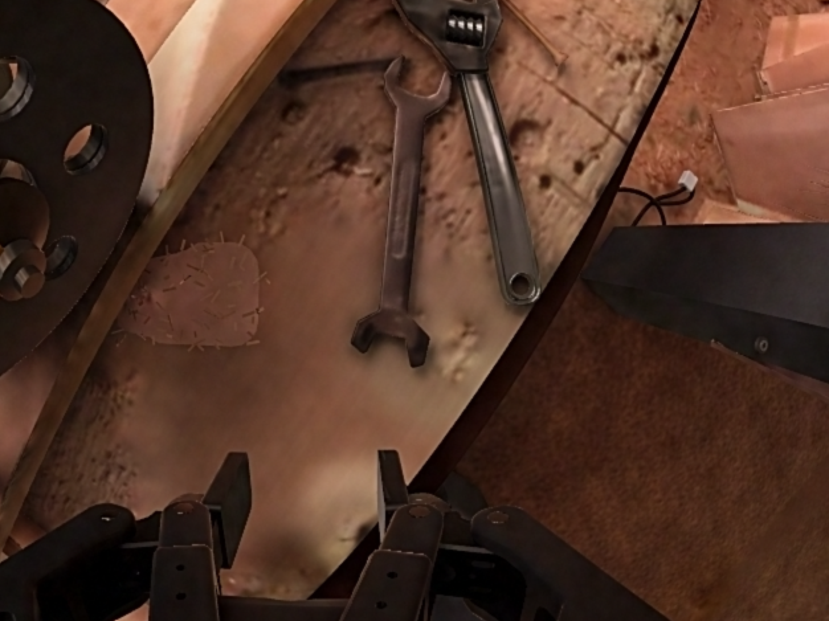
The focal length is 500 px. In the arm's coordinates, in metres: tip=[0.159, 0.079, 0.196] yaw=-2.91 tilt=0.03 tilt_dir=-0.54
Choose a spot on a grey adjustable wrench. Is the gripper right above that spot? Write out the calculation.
Grey adjustable wrench: pixel (425, 15)
Where the gripper would land: (331, 383)
Offset right in the image ~ 0.056 m
Offset up in the image ~ 0.199 m
Image right, in the arm's axes = (cos(yaw), sin(yaw)) = (cos(-2.91), sin(-2.91)) = (-0.973, -0.230)
Image up, in the arm's axes = (-sin(yaw), cos(yaw)) = (0.230, -0.973)
Move = offset right * image right + offset up * image up = 0.056 * (-0.973, -0.230) + 0.199 * (0.230, -0.973) = (-0.009, -0.207) m
Goal = tip + move = (0.159, 0.079) + (-0.009, -0.207) = (0.150, -0.128) m
Length of the move = sqrt((-0.009)**2 + (-0.207)**2) = 0.207 m
Lined up (within 0.02 m)? 0.207 >= 0.02, so no
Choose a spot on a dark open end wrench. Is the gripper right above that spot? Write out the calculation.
Dark open end wrench: pixel (421, 109)
Where the gripper would land: (331, 383)
Offset right in the image ~ 0.052 m
Offset up in the image ~ 0.146 m
Image right, in the arm's axes = (cos(yaw), sin(yaw)) = (cos(-2.91), sin(-2.91)) = (-0.973, -0.230)
Image up, in the arm's axes = (-sin(yaw), cos(yaw)) = (0.230, -0.973)
Move = offset right * image right + offset up * image up = 0.052 * (-0.973, -0.230) + 0.146 * (0.230, -0.973) = (-0.017, -0.154) m
Goal = tip + move = (0.159, 0.079) + (-0.017, -0.154) = (0.142, -0.075) m
Length of the move = sqrt((-0.017)**2 + (-0.154)**2) = 0.155 m
Lined up (within 0.02 m)? 0.155 >= 0.02, so no
